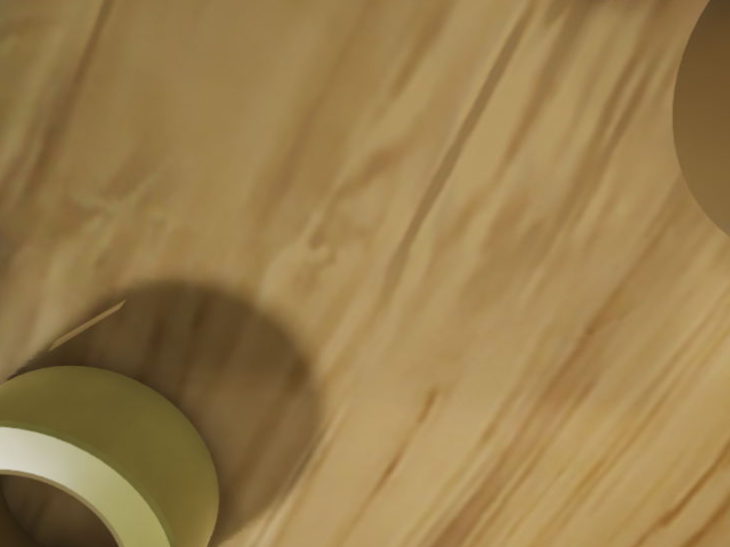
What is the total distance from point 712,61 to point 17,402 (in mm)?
222

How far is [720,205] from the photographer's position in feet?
0.382

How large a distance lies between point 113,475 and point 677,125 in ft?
0.623

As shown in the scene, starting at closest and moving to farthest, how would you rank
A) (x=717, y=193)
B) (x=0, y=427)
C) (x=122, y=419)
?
(x=717, y=193) < (x=0, y=427) < (x=122, y=419)

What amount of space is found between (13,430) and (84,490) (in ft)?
0.097

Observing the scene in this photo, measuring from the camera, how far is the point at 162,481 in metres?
0.181

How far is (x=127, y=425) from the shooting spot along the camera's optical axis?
0.186 m

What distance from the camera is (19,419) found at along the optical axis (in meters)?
0.168

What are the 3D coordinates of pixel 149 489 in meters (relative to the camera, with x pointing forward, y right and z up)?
(0.174, -0.073, -0.072)

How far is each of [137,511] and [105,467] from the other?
0.061 ft

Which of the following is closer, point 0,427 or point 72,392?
point 0,427

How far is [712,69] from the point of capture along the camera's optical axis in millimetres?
106

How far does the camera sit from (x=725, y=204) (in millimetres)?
114

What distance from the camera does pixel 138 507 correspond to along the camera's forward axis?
172 millimetres

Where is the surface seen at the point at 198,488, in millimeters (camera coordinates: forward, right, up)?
(202, -65, -84)

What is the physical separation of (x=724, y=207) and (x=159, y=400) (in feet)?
0.652

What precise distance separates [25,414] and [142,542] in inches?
2.28

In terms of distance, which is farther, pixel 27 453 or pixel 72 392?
pixel 72 392

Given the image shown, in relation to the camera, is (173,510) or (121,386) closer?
(173,510)

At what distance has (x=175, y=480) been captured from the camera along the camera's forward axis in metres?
0.188

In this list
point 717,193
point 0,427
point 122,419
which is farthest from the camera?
point 122,419

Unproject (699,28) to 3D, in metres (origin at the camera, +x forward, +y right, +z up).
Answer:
(0.115, 0.073, 0.053)

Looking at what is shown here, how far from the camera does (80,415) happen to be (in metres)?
0.179
